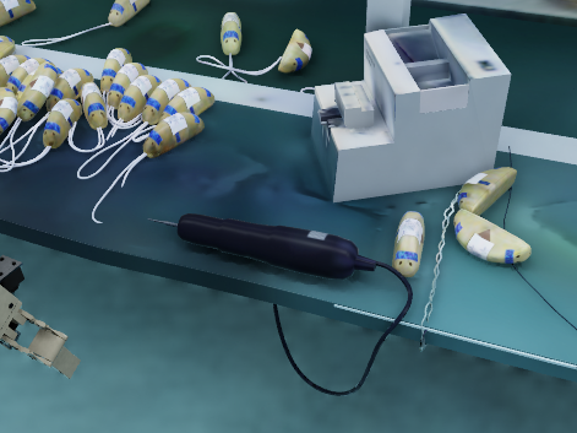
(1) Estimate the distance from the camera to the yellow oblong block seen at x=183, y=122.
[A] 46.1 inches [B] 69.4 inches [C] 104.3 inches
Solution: A
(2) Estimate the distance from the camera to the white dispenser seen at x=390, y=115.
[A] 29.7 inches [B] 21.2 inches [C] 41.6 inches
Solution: C
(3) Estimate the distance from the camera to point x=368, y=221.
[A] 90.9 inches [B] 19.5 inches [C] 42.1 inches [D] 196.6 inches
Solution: C
